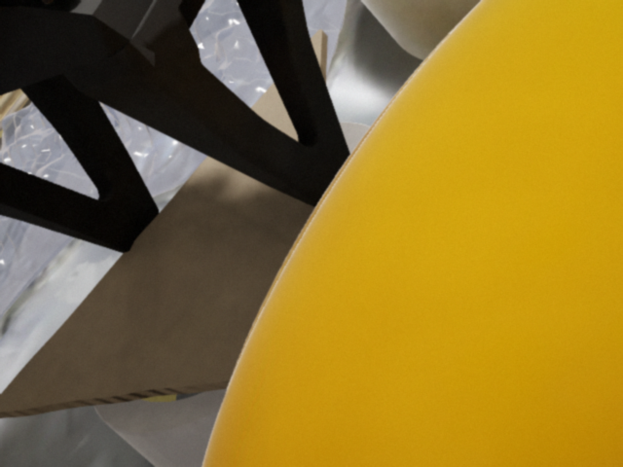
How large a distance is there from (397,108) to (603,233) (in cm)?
6.4

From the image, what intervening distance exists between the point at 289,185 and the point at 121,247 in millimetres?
71

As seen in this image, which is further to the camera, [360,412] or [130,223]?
[130,223]

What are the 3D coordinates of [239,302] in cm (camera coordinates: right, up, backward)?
(-1.6, -1.5, -39.8)

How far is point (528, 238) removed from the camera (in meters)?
0.274

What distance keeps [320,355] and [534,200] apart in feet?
0.142

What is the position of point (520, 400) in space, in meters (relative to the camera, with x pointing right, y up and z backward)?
(0.030, -0.024, -0.260)

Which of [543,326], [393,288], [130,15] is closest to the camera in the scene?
[543,326]

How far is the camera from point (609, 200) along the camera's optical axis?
0.886 feet

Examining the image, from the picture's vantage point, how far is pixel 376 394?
27.7 cm

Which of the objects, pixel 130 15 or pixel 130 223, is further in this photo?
pixel 130 223

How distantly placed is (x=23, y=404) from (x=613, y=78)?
0.198 metres

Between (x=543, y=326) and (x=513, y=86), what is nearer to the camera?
(x=543, y=326)

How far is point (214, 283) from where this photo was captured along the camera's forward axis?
410 mm

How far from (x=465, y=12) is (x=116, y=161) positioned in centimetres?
9.5

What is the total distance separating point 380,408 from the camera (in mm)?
275

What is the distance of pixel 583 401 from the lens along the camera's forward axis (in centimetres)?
25.5

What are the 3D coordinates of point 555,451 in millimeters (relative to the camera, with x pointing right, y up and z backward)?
(34, -31, -254)

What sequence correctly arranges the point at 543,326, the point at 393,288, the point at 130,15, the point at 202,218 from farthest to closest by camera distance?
the point at 202,218
the point at 130,15
the point at 393,288
the point at 543,326

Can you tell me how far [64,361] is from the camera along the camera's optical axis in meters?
0.432

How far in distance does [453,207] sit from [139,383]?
0.443 feet

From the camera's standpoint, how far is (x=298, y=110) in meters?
0.399

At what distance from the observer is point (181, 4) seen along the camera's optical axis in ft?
1.199
